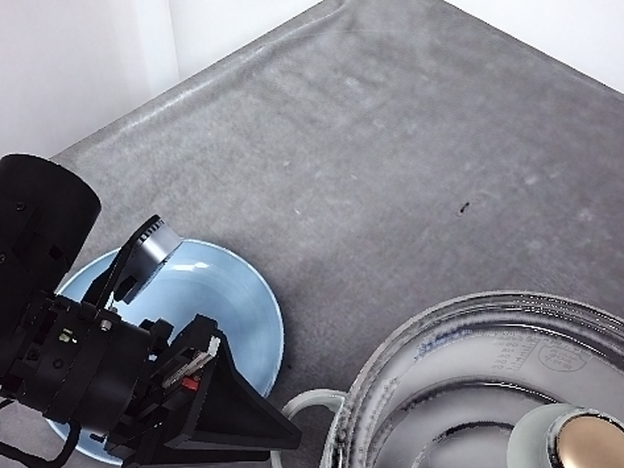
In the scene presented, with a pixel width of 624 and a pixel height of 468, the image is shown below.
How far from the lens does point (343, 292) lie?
0.56m

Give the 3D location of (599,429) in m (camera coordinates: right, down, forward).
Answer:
(0.136, 0.092, 0.301)

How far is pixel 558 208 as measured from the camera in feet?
2.06

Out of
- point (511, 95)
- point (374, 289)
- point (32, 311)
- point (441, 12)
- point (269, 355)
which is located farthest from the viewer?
point (441, 12)

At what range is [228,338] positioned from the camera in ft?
1.72

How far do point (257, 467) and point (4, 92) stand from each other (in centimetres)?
99.7

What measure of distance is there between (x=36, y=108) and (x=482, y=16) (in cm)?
90.2

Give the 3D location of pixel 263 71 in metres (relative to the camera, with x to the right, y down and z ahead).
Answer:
(-0.059, -0.195, 0.734)

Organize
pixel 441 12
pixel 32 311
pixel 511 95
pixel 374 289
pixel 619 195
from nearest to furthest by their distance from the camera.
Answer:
1. pixel 32 311
2. pixel 374 289
3. pixel 619 195
4. pixel 511 95
5. pixel 441 12

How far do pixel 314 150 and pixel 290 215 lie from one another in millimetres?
91

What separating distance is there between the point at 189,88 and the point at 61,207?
1.359 ft

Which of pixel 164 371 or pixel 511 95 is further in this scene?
pixel 511 95

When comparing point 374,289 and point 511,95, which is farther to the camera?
point 511,95

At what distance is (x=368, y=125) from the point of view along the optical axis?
27.06 inches

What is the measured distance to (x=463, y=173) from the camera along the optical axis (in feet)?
2.14

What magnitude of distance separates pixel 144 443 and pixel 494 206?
417 millimetres

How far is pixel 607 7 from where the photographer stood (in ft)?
2.27

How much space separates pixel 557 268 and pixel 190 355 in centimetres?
41.6

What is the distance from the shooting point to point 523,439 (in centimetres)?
32.4

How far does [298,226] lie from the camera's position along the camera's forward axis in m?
0.60

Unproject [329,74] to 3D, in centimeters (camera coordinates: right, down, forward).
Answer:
(2.0, -19.1, 73.6)

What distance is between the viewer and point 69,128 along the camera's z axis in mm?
1343

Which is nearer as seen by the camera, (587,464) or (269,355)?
(587,464)
